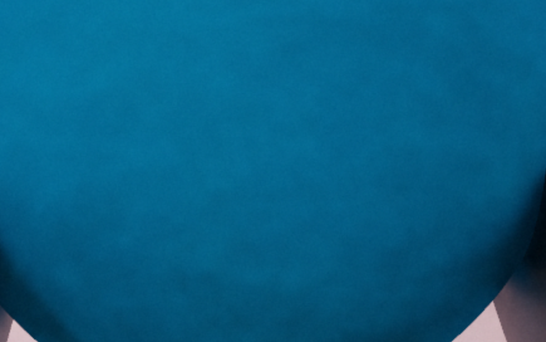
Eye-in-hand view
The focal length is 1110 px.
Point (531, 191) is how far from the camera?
I'd say 9.5 centimeters.
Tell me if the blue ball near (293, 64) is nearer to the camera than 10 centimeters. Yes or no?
yes
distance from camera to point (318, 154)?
About 8.1 centimeters from the camera.
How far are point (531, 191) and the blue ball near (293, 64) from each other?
I get 2.7 centimeters.
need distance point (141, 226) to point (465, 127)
Looks like 2.6 centimeters.
